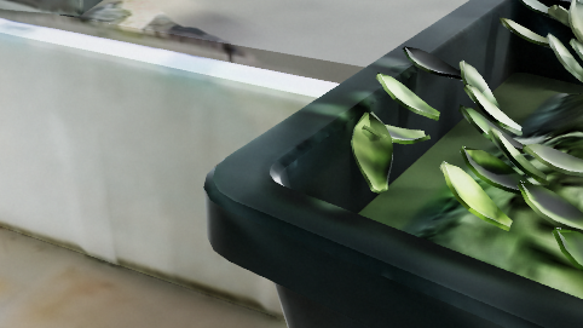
Q1. Report the depth value at the point at (x=188, y=270).
A1. 18.4 in

Q2. Report the depth value at the point at (x=409, y=85).
A2. 7.0 in

Q3. Report the depth value at the point at (x=374, y=155).
A3. 5.5 in

Q4. Report the depth value at the point at (x=576, y=4).
A4. 7.8 in

